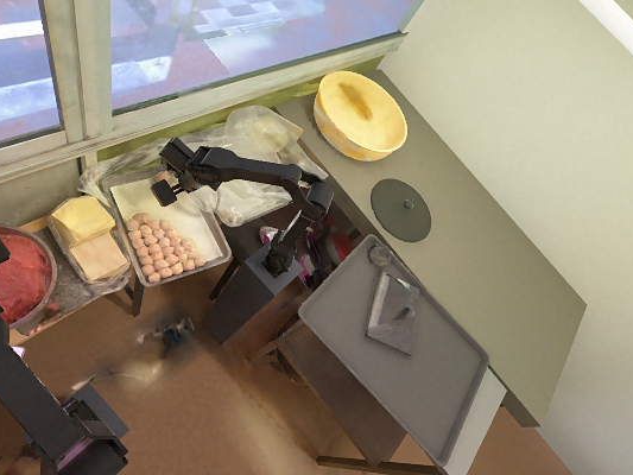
| the yellow basin located at x=342, y=94 distance from viewpoint | 159.3 cm. |
| measured distance the large grey tray located at x=430, y=393 to the yellow basin located at x=342, y=94 | 120.0 cm. |
| sensor-to-large grey tray located at x=430, y=393 distance | 114.4 cm. |
| the spot at pixel x=518, y=63 distance from the shallow rectangular tray located at x=226, y=257 | 133.0 cm. |
| deeper of the spot at pixel x=74, y=259 and the shallow rectangular tray located at x=226, y=257 | The shallow rectangular tray located at x=226, y=257. |
| distance from camera to the spot at pixel x=518, y=63 | 145.2 cm. |
